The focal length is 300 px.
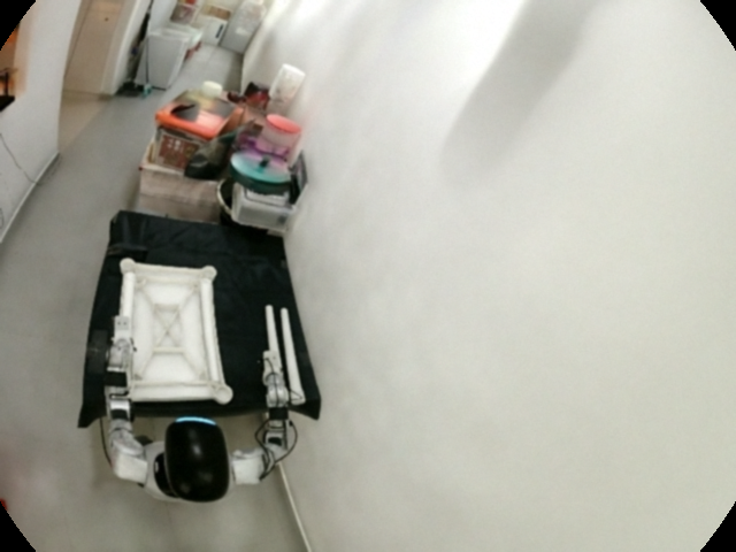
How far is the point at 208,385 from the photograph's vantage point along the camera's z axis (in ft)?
2.872

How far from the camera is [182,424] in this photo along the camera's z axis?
36.3cm

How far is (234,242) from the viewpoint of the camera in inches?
54.16

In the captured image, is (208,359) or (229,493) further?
(208,359)

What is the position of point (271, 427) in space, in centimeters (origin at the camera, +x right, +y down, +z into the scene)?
(-27.5, 43.3, 74.5)

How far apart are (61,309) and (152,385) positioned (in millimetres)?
1253

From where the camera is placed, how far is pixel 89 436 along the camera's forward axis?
88.9 cm

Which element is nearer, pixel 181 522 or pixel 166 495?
pixel 166 495

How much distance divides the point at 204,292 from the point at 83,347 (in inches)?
42.25

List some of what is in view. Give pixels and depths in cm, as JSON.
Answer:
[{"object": "white table leg", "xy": [207, 327], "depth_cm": 98.9}, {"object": "translucent box", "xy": [255, 212], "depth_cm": 129.6}, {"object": "pot lid", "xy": [274, 175], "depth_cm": 135.1}]

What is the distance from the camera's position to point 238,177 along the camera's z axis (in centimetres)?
124.2

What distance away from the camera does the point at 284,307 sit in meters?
1.319

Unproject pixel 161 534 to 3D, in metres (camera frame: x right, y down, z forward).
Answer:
(-1.023, 1.280, 0.811)

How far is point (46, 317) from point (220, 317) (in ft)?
4.478

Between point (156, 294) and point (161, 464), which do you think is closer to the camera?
point (161, 464)

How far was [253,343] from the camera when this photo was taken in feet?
3.645

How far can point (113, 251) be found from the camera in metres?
0.922

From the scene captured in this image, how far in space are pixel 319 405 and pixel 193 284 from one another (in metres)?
0.721
